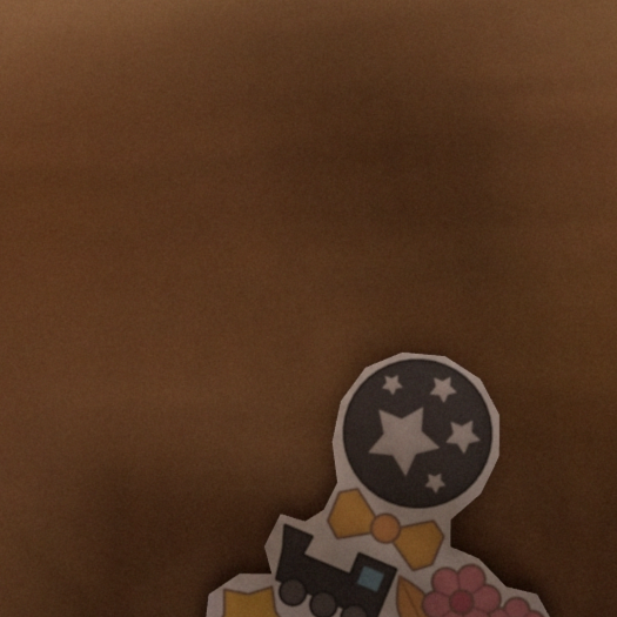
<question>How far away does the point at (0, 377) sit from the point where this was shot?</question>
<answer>9.8cm.</answer>
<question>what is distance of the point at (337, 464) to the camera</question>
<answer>9.3cm.</answer>
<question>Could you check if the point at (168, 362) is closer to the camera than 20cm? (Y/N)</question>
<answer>Y.</answer>
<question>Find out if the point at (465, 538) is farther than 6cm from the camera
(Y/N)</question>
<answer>Y.</answer>
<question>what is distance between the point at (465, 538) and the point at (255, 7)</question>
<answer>11.5cm.</answer>
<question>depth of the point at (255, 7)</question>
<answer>9.5cm.</answer>
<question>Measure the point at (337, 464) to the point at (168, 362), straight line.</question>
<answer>3.9cm.</answer>
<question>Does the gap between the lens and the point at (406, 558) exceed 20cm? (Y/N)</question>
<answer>N.</answer>
